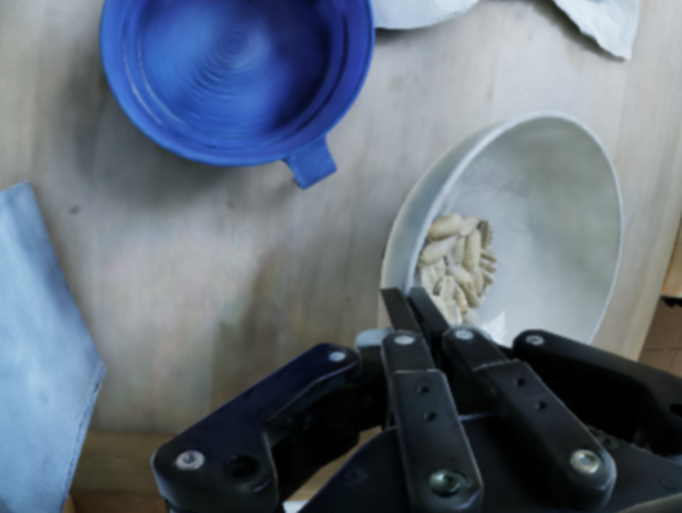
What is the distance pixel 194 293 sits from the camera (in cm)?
24.6

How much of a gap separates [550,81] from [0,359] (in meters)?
0.300

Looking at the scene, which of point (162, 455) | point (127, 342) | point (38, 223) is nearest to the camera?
point (162, 455)

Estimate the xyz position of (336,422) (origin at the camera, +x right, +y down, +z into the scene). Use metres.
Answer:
(-0.001, 0.042, 0.121)

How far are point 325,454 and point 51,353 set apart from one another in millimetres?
138

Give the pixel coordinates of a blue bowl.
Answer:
(188, 52)

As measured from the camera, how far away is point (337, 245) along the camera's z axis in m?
0.257

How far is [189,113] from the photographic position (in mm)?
215

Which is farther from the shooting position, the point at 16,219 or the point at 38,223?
the point at 38,223

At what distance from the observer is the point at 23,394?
0.490 feet

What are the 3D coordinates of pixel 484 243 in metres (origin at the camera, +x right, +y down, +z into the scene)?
(0.069, -0.006, 0.233)

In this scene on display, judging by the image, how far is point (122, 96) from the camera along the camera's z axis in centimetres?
17.0

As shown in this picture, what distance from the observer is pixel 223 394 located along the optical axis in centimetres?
26.6

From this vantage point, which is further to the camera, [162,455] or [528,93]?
[528,93]

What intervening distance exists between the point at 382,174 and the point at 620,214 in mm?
124

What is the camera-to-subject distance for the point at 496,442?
0.293ft

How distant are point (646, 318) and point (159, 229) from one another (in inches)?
13.76

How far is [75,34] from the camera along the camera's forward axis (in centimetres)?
19.4
